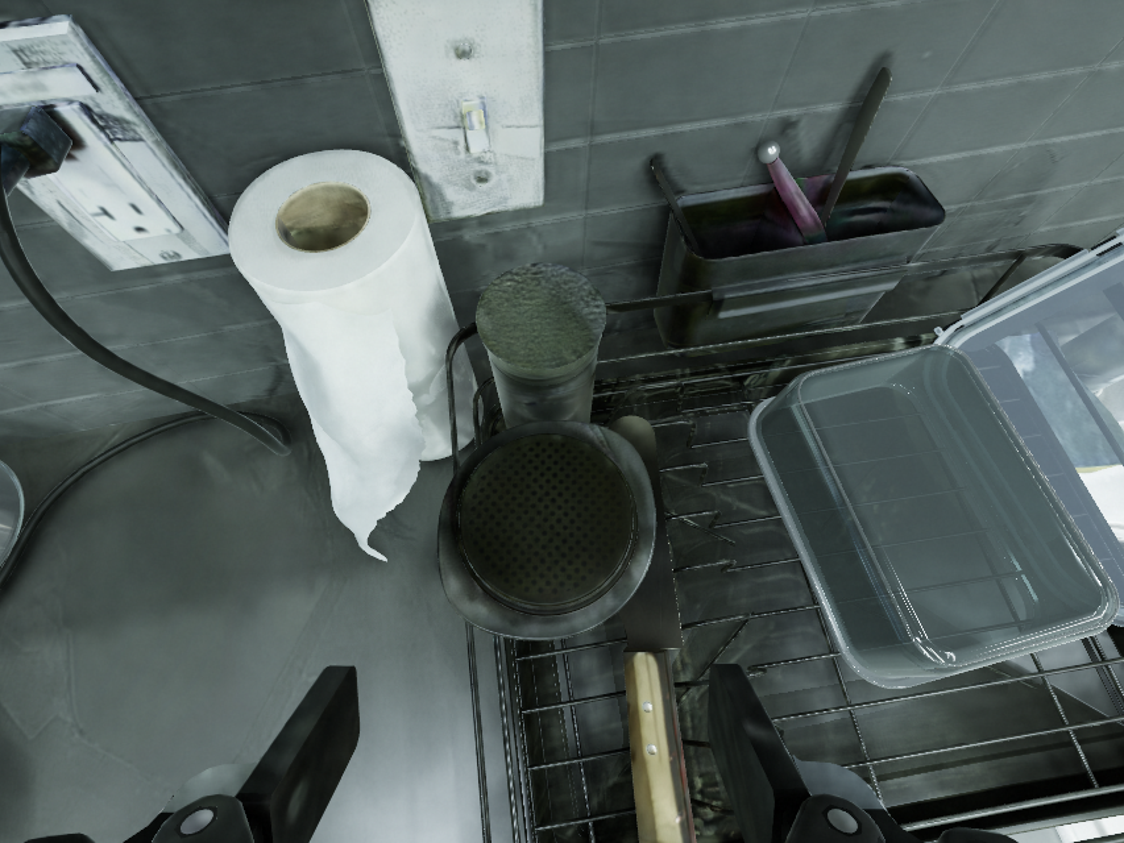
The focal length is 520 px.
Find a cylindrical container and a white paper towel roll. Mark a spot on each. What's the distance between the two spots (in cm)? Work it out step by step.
Cylindrical container: pixel (550, 347), depth ≈ 21.9 cm
White paper towel roll: pixel (365, 237), depth ≈ 21.8 cm
Offset across the image ≈ 9.0 cm
Depth offset = 21.9 − 21.8 = 0.1 cm
Total distance = √(offset across the image² + depth offset²) = √(9.0² + 0.1²) = 9.0 cm
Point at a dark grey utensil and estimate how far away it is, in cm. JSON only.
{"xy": [871, 104], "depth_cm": 27.2}
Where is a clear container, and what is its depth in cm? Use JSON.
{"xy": [866, 518], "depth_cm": 26.5}
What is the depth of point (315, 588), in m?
0.357
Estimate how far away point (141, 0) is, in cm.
17.8
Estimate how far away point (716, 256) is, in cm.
35.9
